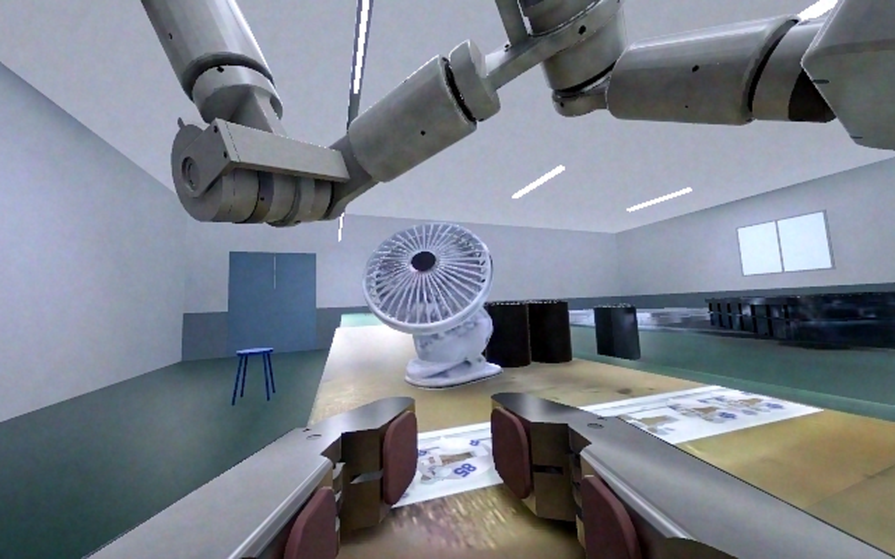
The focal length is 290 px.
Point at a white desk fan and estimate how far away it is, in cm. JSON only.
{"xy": [418, 271], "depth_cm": 30.3}
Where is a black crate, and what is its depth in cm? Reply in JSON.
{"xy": [862, 315], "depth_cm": 45.2}
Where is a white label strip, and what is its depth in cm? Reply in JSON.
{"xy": [652, 405], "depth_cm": 21.6}
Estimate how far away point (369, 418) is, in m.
0.12
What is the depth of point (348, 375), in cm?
37.4
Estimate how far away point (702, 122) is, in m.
0.20
